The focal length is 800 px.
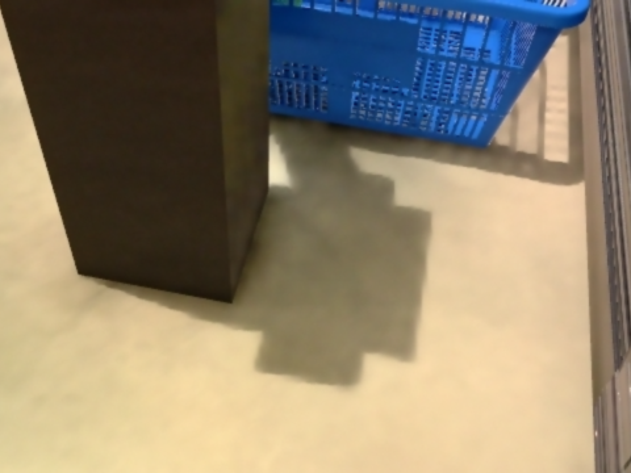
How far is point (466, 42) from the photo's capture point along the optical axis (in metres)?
0.940

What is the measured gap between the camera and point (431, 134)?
2.708 ft

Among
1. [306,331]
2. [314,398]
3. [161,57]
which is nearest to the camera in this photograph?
[161,57]

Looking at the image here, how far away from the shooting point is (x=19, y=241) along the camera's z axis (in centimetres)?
72.1

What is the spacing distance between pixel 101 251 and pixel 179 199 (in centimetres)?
11.2

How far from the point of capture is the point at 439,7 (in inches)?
26.56

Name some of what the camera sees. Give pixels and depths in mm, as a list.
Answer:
- blue shopping basket (327,24): 728 mm

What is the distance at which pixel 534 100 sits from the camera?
2.901 feet

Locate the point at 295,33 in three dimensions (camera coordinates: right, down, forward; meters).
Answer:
(-0.019, -0.190, 0.744)

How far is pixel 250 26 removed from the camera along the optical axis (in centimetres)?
56.4

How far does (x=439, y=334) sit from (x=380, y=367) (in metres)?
0.062

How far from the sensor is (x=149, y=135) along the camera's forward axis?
0.551 meters

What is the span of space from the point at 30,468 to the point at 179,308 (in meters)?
0.175

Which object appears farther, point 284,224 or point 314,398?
point 284,224

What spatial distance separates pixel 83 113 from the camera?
54.7cm

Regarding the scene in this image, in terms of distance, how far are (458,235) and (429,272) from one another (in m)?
0.055

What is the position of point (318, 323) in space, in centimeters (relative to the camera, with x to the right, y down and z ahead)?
(0.3, 7.4, 67.8)
